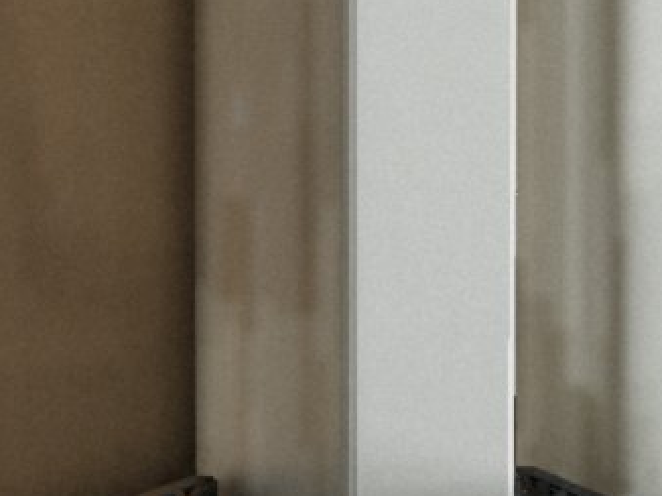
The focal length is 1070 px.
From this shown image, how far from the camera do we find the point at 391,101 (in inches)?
4.02

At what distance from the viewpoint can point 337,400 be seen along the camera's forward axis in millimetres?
104

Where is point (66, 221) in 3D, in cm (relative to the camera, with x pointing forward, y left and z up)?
(13.5, 3.2, 0.3)

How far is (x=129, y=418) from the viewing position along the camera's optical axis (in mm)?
141

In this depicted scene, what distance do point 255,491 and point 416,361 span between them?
0.031 m

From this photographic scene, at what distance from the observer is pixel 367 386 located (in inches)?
4.07

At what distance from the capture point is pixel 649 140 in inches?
5.31

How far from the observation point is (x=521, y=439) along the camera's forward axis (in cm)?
16.5

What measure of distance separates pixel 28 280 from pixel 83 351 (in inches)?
0.45

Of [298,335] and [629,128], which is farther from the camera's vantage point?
[629,128]

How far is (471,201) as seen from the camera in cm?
10.7

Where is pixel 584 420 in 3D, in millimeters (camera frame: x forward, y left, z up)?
(150, -36, -24)

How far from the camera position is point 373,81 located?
0.101m

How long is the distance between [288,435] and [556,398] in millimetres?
55

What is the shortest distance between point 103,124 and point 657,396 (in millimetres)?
79

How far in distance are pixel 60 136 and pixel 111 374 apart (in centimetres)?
3.1

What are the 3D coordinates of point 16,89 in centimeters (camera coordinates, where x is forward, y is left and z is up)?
(13.1, 3.8, 1.9)

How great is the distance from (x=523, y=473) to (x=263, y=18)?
0.062 m

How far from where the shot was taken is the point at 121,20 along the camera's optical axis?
13.6 centimetres
